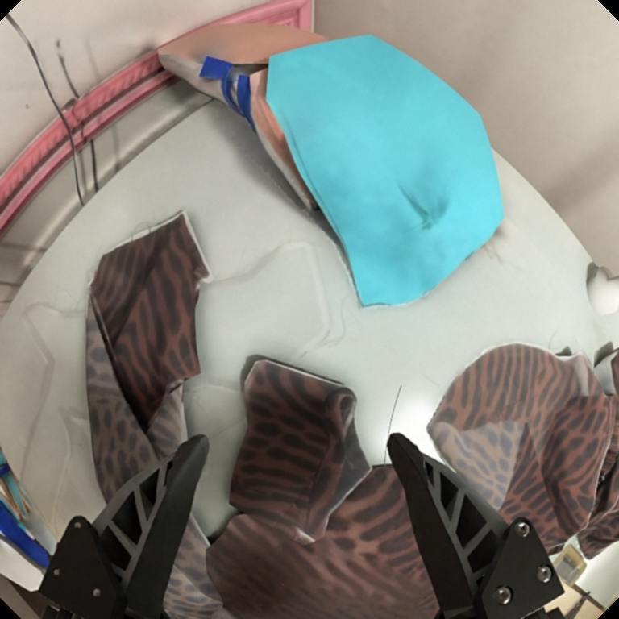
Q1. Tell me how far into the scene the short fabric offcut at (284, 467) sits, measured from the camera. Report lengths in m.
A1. ~0.151 meters.

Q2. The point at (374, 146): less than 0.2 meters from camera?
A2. Yes.

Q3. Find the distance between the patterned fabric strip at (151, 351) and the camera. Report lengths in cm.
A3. ~15.8 centimeters.

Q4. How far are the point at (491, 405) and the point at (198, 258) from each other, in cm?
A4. ~21.4 centimeters.

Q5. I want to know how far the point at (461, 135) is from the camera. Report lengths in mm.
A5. ~148 millimeters.

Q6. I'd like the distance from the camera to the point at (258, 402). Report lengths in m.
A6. ~0.158 meters.

